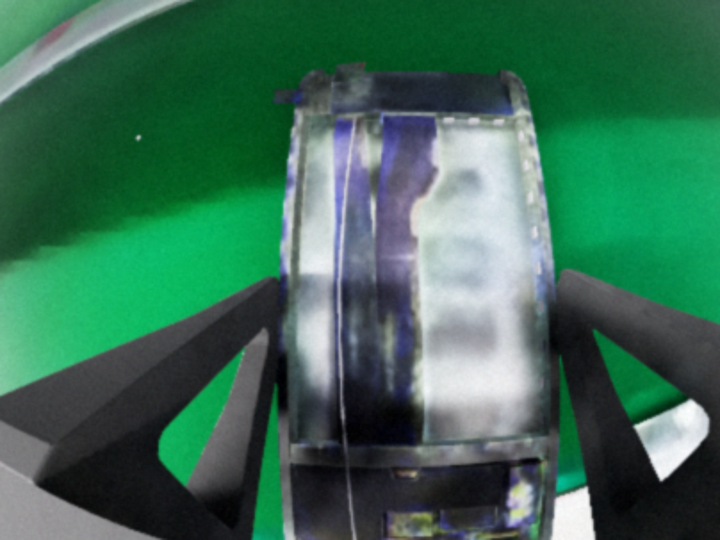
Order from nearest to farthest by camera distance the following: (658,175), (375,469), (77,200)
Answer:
1. (375,469)
2. (658,175)
3. (77,200)

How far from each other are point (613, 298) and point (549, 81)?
0.134 m

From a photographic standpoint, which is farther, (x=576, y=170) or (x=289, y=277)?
(x=576, y=170)

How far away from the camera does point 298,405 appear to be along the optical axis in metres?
0.097

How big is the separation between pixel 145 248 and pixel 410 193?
12.2cm

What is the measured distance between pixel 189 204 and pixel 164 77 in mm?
86

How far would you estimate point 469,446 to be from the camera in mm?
88

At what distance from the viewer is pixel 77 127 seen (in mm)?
176

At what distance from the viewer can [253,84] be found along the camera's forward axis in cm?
16.4

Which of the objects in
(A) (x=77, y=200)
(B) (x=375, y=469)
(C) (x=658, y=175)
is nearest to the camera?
(B) (x=375, y=469)

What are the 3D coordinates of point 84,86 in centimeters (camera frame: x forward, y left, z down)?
(18.4, 18.4, -11.6)

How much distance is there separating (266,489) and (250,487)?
6.4 cm

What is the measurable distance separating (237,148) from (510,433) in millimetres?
151

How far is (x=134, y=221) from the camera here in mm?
156

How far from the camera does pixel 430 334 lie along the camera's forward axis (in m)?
0.098

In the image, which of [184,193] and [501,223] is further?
[184,193]

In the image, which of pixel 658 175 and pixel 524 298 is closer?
pixel 524 298

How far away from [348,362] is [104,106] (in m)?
0.207

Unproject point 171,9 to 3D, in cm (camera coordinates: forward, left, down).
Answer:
(18.8, 12.9, -16.8)

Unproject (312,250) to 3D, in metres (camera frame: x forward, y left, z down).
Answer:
(0.105, 0.013, -0.005)

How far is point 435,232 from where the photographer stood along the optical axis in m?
0.103

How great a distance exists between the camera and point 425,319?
9.8 cm

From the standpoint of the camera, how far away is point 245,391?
0.085 metres
